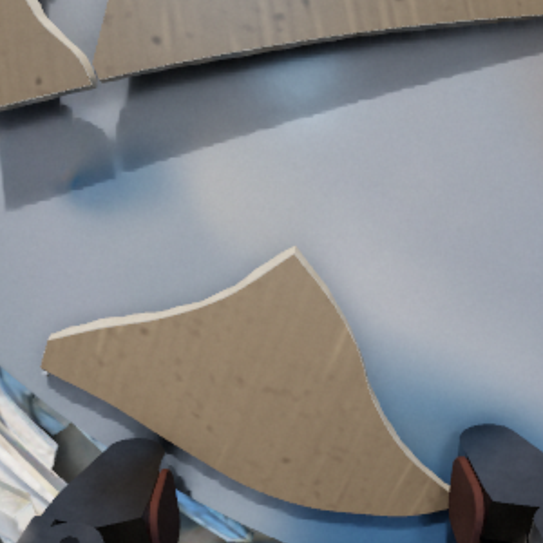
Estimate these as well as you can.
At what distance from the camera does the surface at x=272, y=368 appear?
roughly 15.2 centimetres

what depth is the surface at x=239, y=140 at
roughly 14.5 centimetres

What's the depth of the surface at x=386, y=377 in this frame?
roughly 15.6 centimetres

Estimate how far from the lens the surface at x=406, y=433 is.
roughly 15.9 centimetres

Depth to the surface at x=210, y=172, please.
roughly 14.7 centimetres

